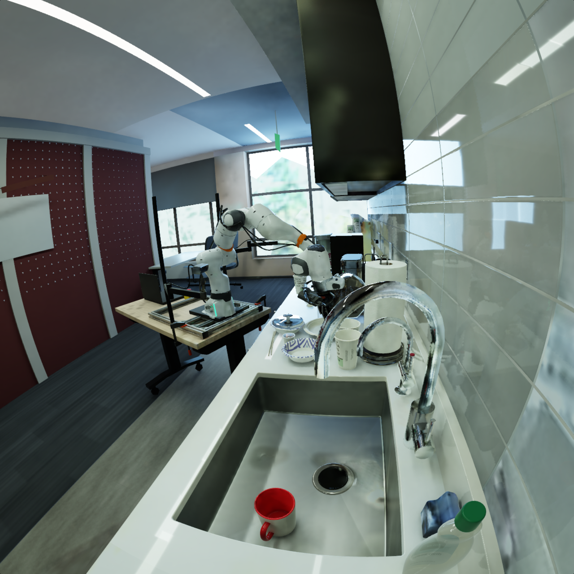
1. depth from camera for the patterned bowl at (x=302, y=350)
(1) 201.7 centimeters
(2) 101.7 centimeters
2
2. How far is the laptop computer at (x=154, y=293) from me, looking through this camera?
(1) 120.7 centimeters
(2) 204.0 centimeters
2
3. Give the depth of the shiny lid at (x=283, y=322) relative to the camera.
(1) 117.0 centimeters
(2) 238.6 centimeters
1
